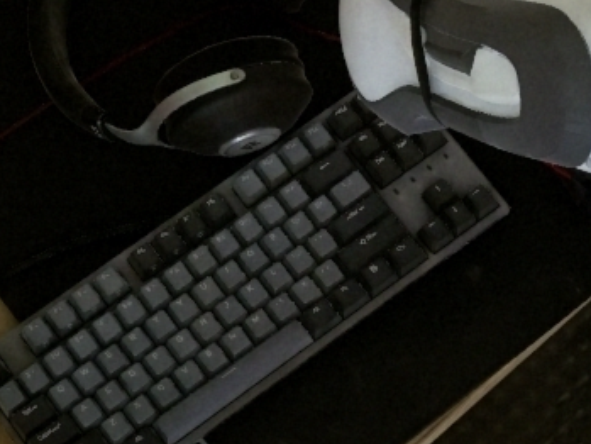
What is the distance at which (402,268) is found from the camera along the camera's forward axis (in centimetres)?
124.1

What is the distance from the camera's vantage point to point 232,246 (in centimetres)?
124.2

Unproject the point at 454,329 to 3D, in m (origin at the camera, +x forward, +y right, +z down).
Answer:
(1.253, 0.107, 0.072)

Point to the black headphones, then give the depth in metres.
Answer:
[209, 111], 1.216 metres

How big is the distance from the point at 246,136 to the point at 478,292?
0.620ft

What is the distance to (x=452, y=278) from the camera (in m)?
1.27

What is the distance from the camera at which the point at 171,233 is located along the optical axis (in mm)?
1243

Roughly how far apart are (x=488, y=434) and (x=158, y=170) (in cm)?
81.6

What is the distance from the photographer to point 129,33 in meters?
1.34

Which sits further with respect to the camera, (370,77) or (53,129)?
(53,129)

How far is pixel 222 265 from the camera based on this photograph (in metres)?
1.25

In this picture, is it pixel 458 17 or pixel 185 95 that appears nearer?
pixel 458 17

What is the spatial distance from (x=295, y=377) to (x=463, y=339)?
0.12m

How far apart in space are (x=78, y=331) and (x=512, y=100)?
56.7 cm

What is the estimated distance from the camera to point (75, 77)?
132.9 cm

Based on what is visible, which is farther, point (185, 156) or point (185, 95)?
point (185, 156)

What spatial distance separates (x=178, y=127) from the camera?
1.23 metres

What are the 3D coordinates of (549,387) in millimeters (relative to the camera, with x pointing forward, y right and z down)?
(2029, 275, 179)
